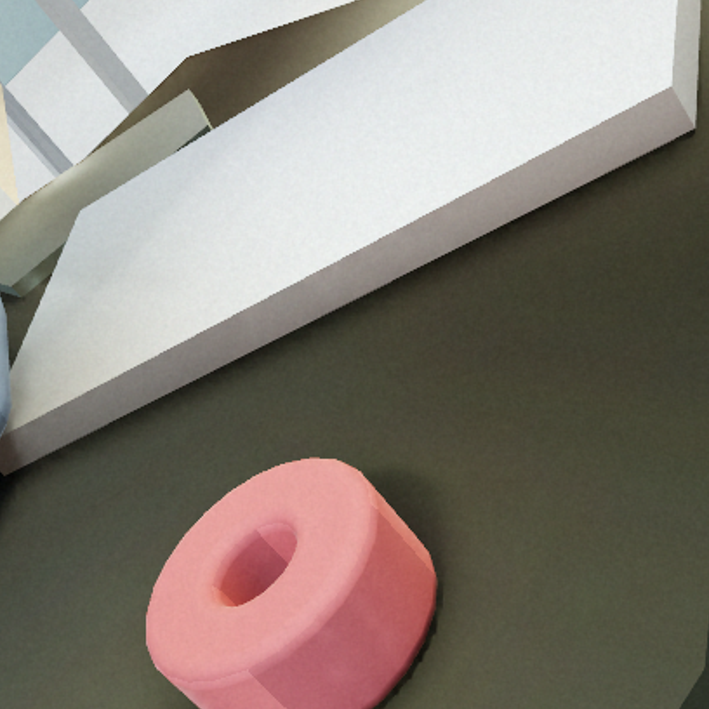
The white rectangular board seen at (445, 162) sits 21.6cm from the camera.
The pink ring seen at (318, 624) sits 14.0cm from the camera.
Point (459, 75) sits 23.7cm from the camera.
